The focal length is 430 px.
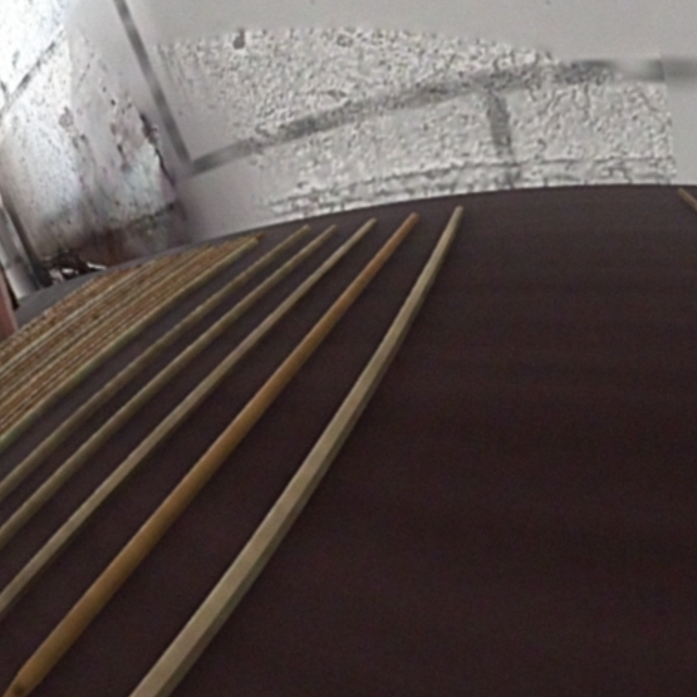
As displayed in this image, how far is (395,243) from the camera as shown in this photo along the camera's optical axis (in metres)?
0.160

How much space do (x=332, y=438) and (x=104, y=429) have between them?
0.213 feet

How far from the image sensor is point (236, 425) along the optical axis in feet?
0.277

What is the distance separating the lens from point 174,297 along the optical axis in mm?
181

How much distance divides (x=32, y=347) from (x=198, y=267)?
110 mm

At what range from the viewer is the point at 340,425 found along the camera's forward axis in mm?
76

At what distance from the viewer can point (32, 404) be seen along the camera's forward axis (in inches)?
5.03

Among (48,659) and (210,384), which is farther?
(210,384)

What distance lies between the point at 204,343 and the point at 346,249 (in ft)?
0.232

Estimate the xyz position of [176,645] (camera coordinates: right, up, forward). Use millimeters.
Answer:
(-21, -39, 43)

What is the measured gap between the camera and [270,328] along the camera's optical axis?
126 millimetres

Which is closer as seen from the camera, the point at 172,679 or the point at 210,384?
the point at 172,679

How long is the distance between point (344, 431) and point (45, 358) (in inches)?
6.97

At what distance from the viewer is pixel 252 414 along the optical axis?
8.8 cm

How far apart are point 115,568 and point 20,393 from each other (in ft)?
0.429

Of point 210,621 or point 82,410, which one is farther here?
point 82,410

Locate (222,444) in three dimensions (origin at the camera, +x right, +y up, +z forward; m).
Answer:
(-0.024, -0.019, 0.080)

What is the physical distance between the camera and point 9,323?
277 millimetres

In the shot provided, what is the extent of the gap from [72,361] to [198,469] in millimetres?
121

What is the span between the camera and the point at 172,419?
0.307 ft

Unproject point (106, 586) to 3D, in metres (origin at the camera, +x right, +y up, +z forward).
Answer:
(-0.038, -0.039, 0.054)
